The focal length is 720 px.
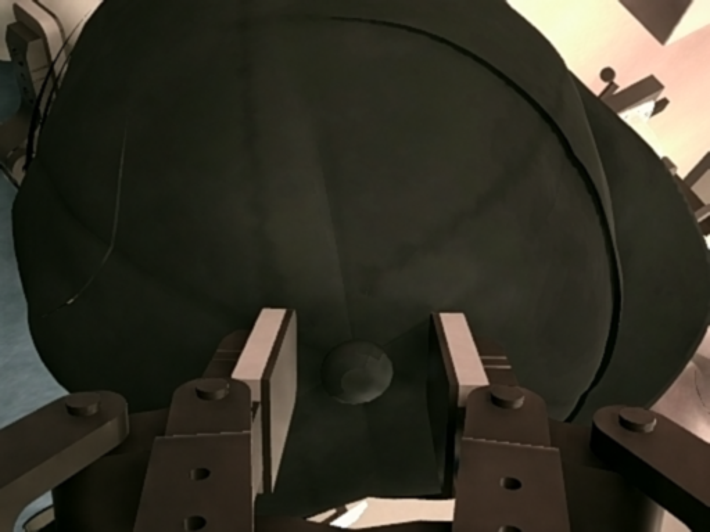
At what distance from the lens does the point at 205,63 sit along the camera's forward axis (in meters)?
0.166

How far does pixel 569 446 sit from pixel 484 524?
39 mm

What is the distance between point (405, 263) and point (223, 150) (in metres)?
0.046

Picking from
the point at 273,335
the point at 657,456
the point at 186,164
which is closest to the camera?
the point at 657,456

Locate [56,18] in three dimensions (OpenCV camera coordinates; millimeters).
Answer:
(-102, -84, 246)

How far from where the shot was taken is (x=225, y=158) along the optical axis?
156 millimetres

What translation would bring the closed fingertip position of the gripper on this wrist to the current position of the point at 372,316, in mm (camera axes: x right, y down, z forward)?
(2, -10, 7)

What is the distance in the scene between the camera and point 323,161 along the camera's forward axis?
15.5cm

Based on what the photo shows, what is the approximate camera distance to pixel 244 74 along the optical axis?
16.1cm

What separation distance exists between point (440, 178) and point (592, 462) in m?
0.070

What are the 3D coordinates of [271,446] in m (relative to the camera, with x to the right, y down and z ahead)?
(-0.014, 0.031, 0.123)

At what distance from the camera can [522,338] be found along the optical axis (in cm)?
16.5

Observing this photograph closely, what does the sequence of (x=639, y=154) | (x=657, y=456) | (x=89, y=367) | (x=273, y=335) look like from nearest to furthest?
(x=657, y=456), (x=273, y=335), (x=89, y=367), (x=639, y=154)

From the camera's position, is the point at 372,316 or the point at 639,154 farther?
the point at 639,154

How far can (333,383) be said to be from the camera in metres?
0.157

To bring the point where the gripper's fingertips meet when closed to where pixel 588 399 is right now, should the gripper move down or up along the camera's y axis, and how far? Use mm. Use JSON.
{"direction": "down", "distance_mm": 33}

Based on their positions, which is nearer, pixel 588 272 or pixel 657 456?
pixel 657 456

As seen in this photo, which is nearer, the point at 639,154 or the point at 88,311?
the point at 88,311

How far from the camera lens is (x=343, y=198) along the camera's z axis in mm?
154

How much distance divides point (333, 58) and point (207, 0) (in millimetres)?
40

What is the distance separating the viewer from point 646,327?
0.272 meters

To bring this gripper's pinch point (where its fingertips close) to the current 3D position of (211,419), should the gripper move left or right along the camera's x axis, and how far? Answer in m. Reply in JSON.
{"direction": "left", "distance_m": 0.022}

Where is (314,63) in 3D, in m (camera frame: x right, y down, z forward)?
(-0.009, -0.046, 0.162)

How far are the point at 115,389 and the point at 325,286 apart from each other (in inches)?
2.54

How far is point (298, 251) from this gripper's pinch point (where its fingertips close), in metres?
0.028

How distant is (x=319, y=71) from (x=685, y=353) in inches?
7.82

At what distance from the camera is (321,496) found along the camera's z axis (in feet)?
0.607
